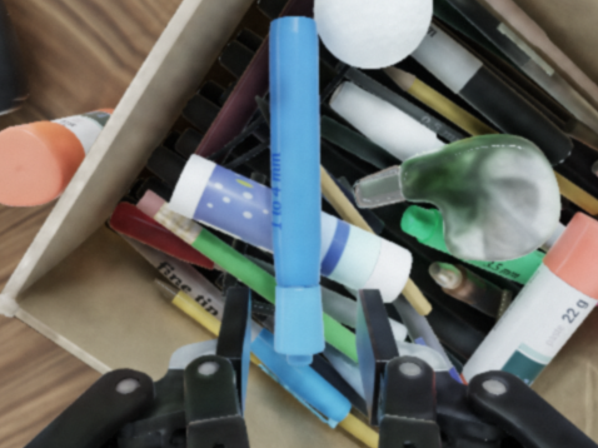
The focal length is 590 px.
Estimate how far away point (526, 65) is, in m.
0.237
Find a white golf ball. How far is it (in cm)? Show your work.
Pixel: (370, 11)
Edges: (314, 6), (432, 6)
Apparent span = 432 − 314 = 118 px
Physical span ≈ 4.1 cm
Distance = focal length × physical span / apparent span = 590 × 4.1 / 118 = 20.5 cm
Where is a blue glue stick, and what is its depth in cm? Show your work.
Pixel: (238, 209)
Edges: (219, 230), (243, 176)
Apparent span = √((243 − 219)² + (230 − 176)²) = 59 px
Physical span ≈ 2.2 cm
Distance = focal length × physical span / apparent span = 590 × 2.2 / 59 = 22.0 cm
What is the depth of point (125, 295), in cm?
25.3
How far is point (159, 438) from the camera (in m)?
0.140
